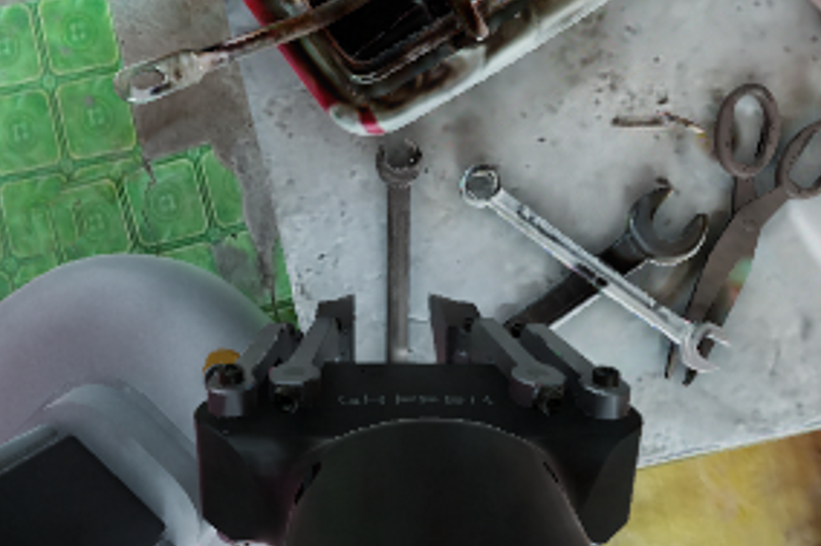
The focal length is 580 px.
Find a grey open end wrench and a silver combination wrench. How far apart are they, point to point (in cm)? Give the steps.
Grey open end wrench: pixel (403, 174), depth ~ 26.2 cm
Silver combination wrench: pixel (579, 264), depth ~ 25.9 cm
Gap in the image plane ~ 8.8 cm
Depth gap = 26.2 - 25.9 = 0.3 cm
Distance = sqrt(gap in the image plane**2 + depth gap**2) = sqrt(8.8**2 + 0.3**2) = 8.8 cm
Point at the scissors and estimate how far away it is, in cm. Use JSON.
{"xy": [738, 235], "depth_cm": 26.2}
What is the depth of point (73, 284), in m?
0.727
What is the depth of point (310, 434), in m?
0.111
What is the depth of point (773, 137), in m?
0.259
